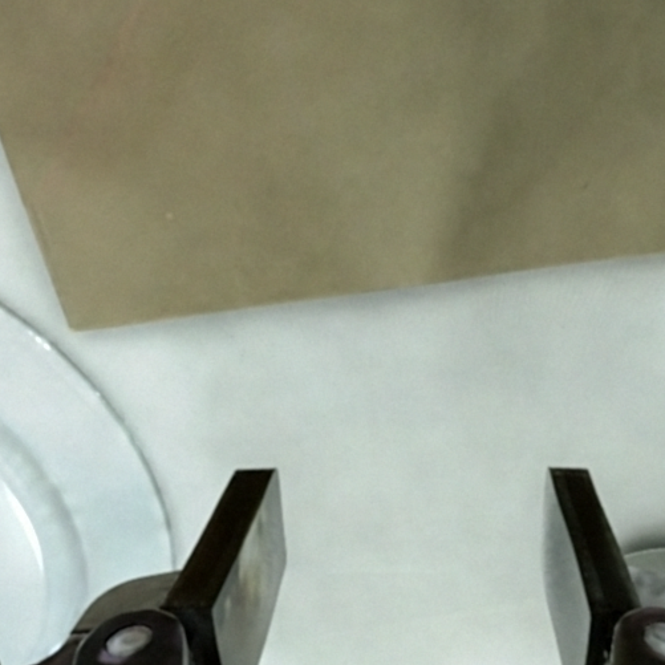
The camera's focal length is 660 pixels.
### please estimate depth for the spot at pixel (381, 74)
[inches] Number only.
6.0

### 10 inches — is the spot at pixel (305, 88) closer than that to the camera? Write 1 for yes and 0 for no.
1

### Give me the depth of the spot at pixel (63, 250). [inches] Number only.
6.9

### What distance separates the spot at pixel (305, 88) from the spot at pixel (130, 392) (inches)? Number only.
3.6

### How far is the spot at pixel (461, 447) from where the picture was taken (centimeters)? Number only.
18.3

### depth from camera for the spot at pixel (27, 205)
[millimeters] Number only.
174

